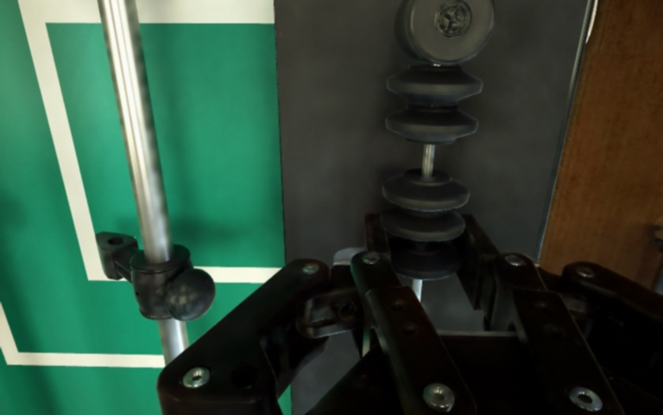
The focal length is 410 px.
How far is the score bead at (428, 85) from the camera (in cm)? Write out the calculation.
Physical size: about 3.0 cm
Endpoints: (386, 85), (482, 85)
Size in pixels = 482 - 386 = 96 px
Distance from the camera = focal length * physical size / size in pixels = 410 * 3.0 / 96 = 12.8 cm
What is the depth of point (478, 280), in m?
0.137
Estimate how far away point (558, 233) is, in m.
1.124
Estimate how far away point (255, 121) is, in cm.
28.2
